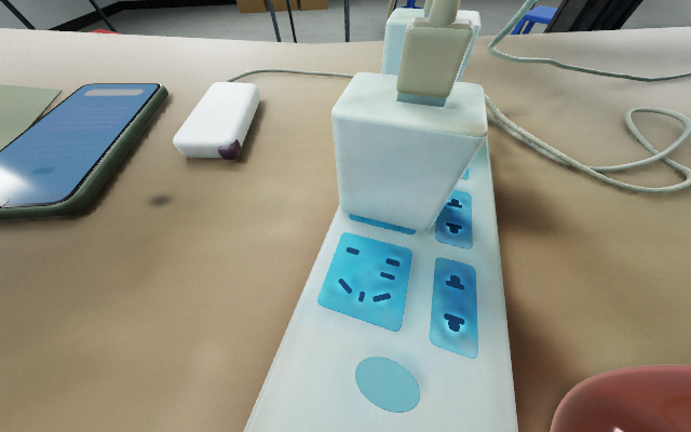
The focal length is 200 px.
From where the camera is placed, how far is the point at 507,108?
20.7 centimetres

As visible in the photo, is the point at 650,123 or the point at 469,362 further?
the point at 650,123

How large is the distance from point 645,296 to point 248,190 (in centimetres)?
24.0

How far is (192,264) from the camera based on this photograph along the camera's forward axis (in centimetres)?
12.0

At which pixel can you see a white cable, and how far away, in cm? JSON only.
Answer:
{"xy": [545, 151], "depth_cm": 16.4}

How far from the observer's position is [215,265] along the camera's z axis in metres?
0.120

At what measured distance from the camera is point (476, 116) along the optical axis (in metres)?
0.057

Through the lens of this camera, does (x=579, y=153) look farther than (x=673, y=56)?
No

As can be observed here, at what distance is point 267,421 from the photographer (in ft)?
0.201

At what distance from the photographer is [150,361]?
9.4 centimetres

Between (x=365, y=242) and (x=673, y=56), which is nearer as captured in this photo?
(x=365, y=242)

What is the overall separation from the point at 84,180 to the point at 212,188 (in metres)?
0.077

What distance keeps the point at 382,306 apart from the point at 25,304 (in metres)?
0.179

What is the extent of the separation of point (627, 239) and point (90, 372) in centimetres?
29.1

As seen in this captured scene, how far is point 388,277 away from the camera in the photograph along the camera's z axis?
8.4 cm

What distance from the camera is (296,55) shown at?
29.9 centimetres

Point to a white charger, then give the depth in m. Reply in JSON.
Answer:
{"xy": [410, 136], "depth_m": 0.058}

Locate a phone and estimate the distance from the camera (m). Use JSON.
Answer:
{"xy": [49, 185], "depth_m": 0.133}

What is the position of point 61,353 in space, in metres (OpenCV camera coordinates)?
(-0.130, 0.063, 0.094)

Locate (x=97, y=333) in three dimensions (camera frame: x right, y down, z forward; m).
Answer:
(-0.120, 0.057, 0.099)

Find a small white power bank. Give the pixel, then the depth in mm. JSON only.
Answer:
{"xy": [204, 129], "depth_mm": 165}
